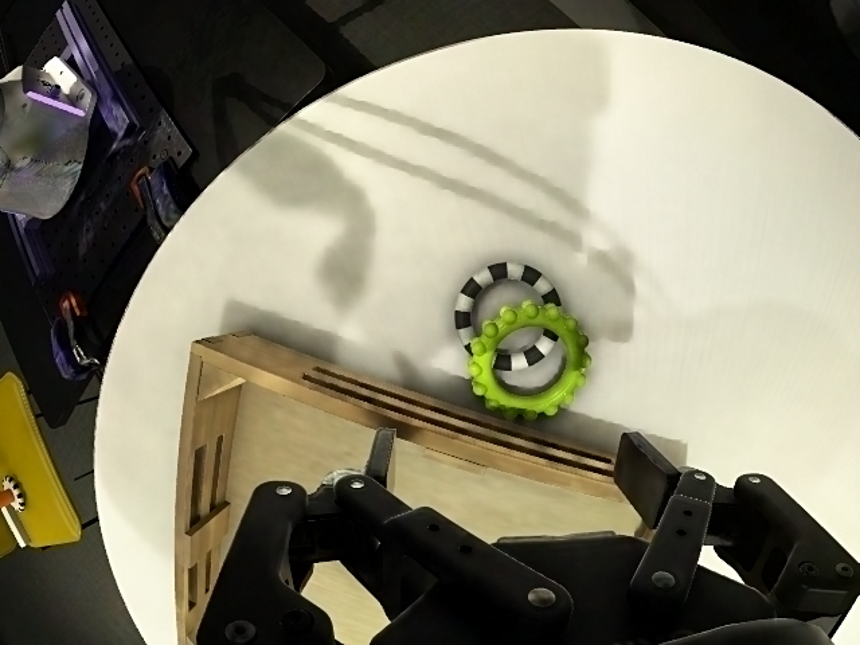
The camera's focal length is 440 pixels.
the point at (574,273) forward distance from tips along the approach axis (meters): 0.085
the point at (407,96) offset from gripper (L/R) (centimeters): 4.4 left
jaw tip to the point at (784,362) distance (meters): 0.209
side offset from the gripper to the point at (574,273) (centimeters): 5.1 right
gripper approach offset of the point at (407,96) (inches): 4.3
